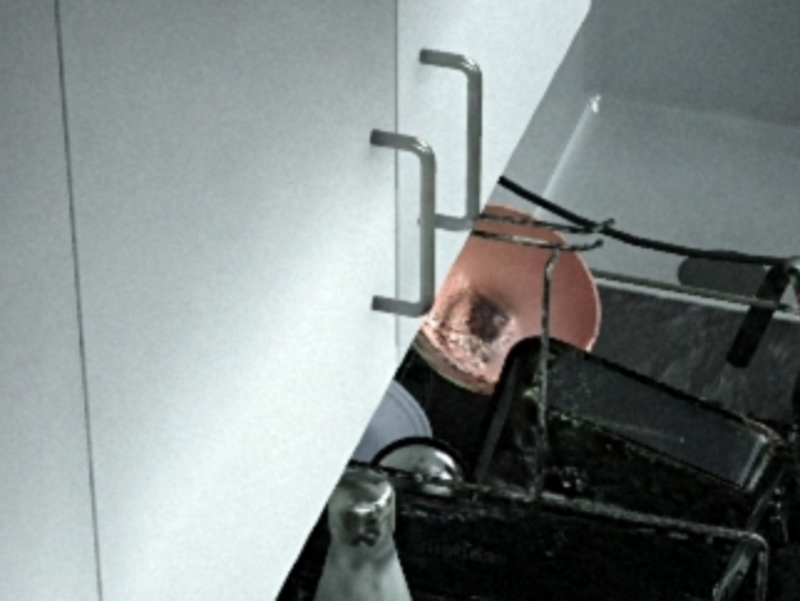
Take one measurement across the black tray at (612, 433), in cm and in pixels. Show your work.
Actual size ≈ 16.5 cm
Edge pixels: (544, 416), (794, 462)
Size in pixels = √((794 − 544)² + (462 − 416)²) = 254 px
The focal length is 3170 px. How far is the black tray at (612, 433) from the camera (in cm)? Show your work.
Depth = focal length × actual size ÷ size in pixels = 3170 × 16.5 ÷ 254 = 205.9 cm
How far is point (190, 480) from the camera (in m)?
1.40
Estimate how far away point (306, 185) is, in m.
1.48
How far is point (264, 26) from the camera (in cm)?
138.1
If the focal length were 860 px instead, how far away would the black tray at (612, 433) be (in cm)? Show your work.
Depth = focal length × actual size ÷ size in pixels = 860 × 16.5 ÷ 254 = 55.9 cm
